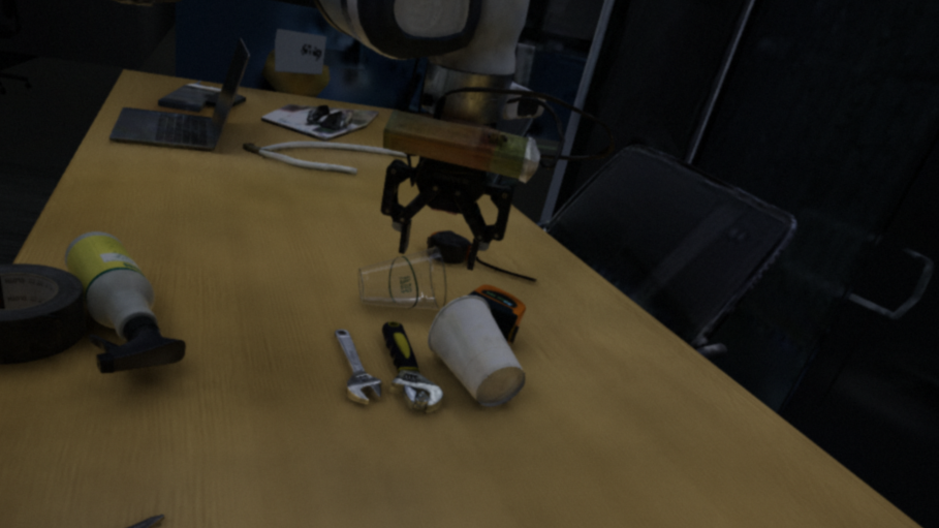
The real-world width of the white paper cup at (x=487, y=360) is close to 2.9 inches.
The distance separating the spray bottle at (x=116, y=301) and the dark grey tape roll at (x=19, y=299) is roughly 4.8 inches.
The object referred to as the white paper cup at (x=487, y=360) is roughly 5.1 inches long.
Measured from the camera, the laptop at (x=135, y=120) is 57.0 inches away.
